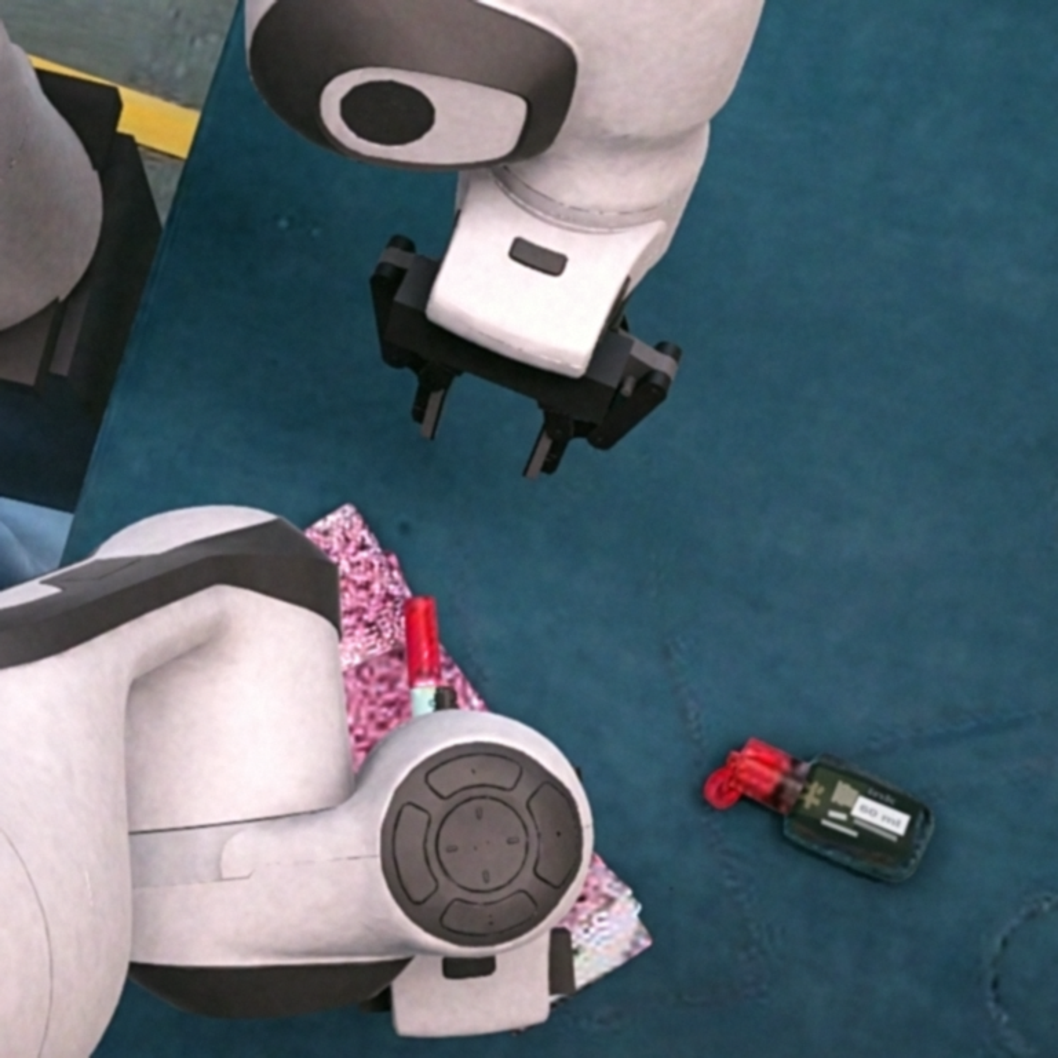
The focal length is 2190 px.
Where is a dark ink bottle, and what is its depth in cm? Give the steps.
Location: (879, 845)
Opposite edges: (800, 791), (925, 849)
Span in the image = sqrt((925 - 800)^2 + (849 - 791)^2) = 138 px
Physical span ≈ 7.0 cm
Depth = focal length * physical span / span in the image = 2190 * 7.0 / 138 = 111.1 cm
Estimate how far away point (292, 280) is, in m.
1.19
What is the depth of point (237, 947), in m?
0.76
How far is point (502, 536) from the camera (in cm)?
116.6
